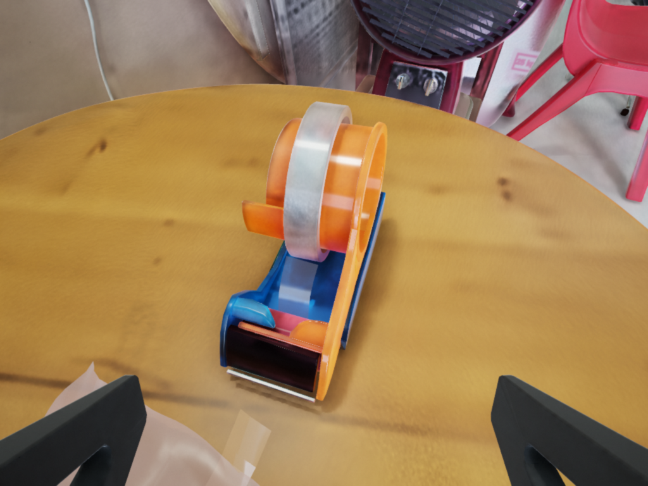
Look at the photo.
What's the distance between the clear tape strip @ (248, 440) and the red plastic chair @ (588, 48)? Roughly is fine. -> Approx. 111 cm.
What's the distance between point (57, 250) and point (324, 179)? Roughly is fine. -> Approx. 22 cm.
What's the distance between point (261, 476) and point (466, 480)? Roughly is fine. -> Approx. 10 cm.
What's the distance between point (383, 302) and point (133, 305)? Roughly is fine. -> Approx. 16 cm.
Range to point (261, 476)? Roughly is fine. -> Approx. 18 cm.
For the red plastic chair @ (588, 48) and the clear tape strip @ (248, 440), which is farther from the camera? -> The red plastic chair.
